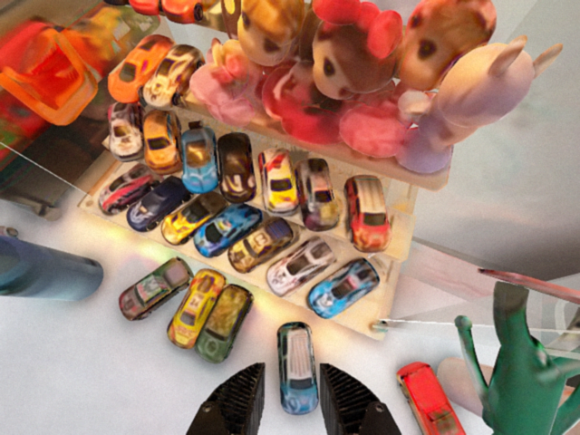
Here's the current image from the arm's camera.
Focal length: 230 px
(1) Measured from the camera, is the dark red toy car located at (148,300) farther than the spot at (308,22)?
Solution: Yep
(2) I need the actual distance from the whitish racer located at (294,275) to the spot at (308,22), not the on-screen one. [cm]
Solution: 17.7cm
(3) In this image, which is closer: the spot at (108,201) or the green toy car located at (213,341)?
Solution: The green toy car located at (213,341)
(4) The whitish racer located at (294,275) — depth (cm)?
Solution: 19.7cm
(5) Of the two, the spot at (222,410) and the spot at (37,175), which is closest to the camera?
Solution: The spot at (222,410)
(6) Which is the closer of the two, the spot at (257,19) or the spot at (156,282)?
Solution: The spot at (257,19)
(7) How far is the spot at (156,282) away from the dark red toy car located at (148,300) (cm)?
Solution: 1.6cm
(8) Could you estimate how far the spot at (430,115) is from the camera (cm)?
Solution: 13.1cm
